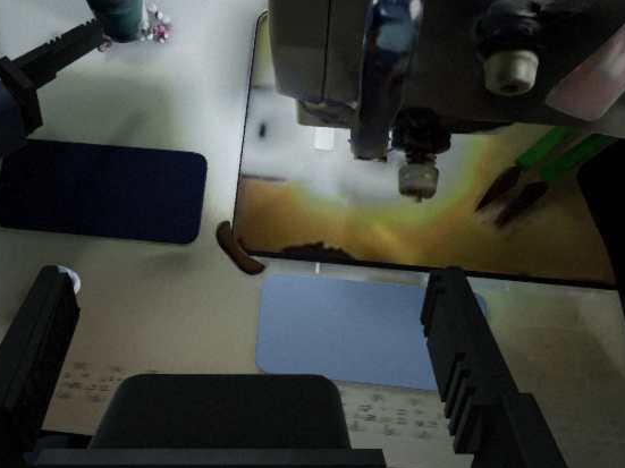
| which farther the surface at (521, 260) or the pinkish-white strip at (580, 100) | The surface at (521, 260). |
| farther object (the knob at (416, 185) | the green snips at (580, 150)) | The green snips. |
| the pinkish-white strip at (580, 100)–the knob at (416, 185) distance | 9 cm. |
